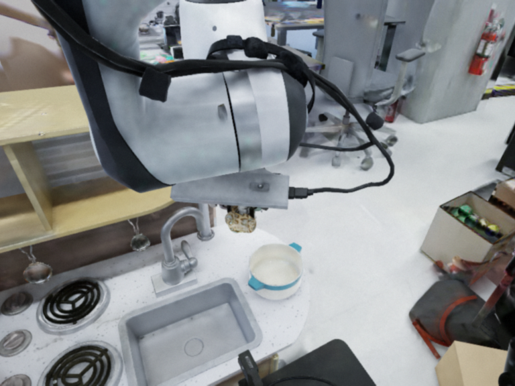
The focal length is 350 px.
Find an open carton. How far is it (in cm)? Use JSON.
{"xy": [450, 256], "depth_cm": 157.6}
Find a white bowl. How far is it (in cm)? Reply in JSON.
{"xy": [271, 267], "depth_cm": 84.5}
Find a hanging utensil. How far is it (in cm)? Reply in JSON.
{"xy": [36, 273], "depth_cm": 69.9}
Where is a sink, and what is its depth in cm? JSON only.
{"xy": [218, 319], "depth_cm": 80.2}
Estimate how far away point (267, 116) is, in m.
0.28
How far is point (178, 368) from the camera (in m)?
0.71
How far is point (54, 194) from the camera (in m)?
0.63
